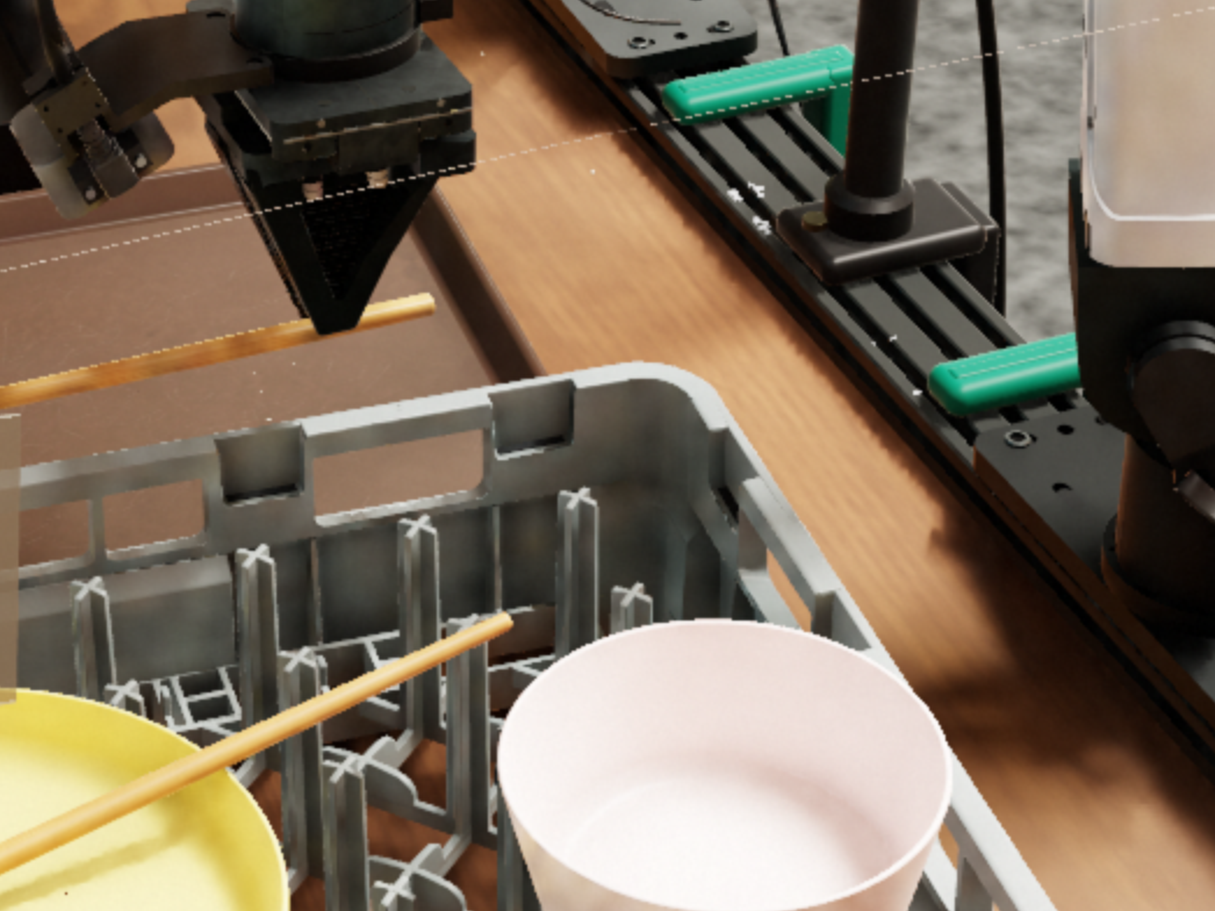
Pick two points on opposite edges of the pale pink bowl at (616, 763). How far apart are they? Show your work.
Real size ≈ 11.5 cm
Edge pixels: (508, 815), (944, 815)
Size in pixels = 944 - 508 = 436 px
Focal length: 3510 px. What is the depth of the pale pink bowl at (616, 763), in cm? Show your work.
Depth = focal length · real size / size in pixels = 3510 · 11.5 / 436 = 92.6 cm
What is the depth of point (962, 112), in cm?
300.8
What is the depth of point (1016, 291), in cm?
276.3
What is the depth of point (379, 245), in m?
1.126
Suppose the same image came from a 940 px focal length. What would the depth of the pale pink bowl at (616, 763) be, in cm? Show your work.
Depth = focal length · real size / size in pixels = 940 · 11.5 / 436 = 24.8 cm
